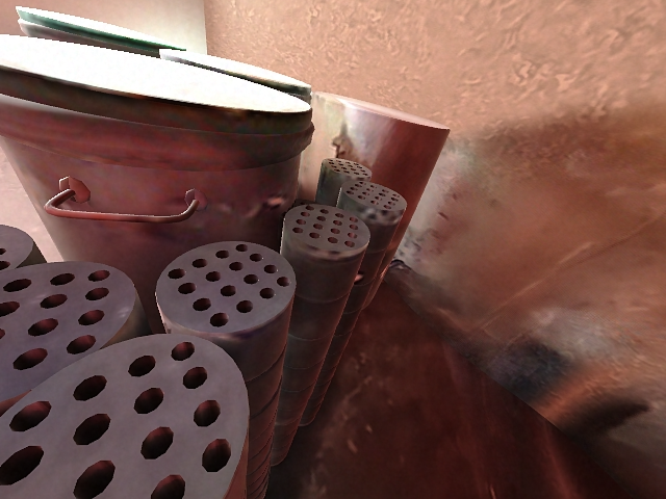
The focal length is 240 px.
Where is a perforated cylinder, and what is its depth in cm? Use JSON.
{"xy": [329, 252], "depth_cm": 23.3}
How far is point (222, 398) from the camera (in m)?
0.12
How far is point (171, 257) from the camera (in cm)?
29.8
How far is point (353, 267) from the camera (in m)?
0.26
